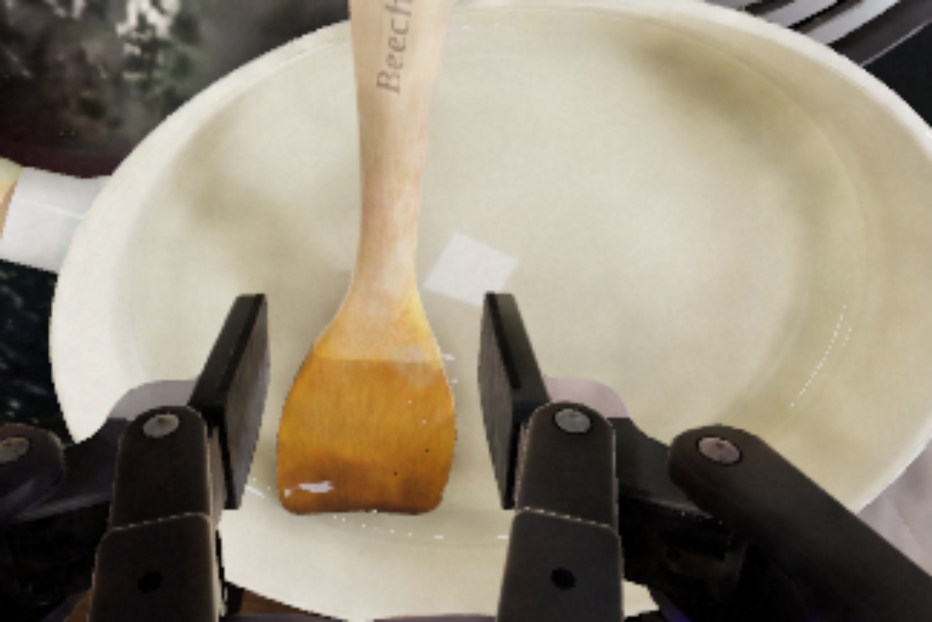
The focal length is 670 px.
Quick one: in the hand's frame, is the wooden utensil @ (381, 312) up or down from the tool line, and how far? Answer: down: 2.9 centimetres
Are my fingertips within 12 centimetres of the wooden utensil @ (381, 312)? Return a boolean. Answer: true
